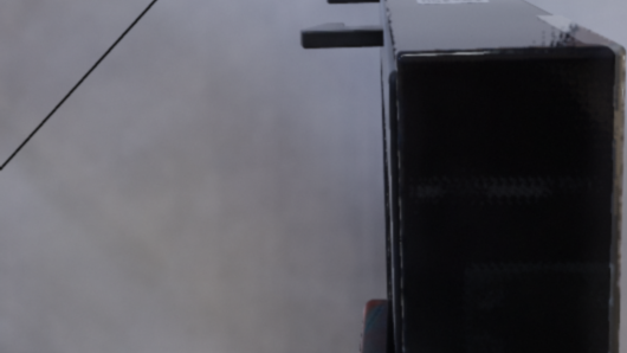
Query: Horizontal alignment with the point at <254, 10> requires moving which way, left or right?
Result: left
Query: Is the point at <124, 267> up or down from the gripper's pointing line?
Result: down
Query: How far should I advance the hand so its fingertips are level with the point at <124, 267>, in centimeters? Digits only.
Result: 26.3
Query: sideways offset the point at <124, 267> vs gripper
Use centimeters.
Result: 17.4 to the left
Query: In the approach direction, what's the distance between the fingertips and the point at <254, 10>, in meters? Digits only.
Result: 0.259
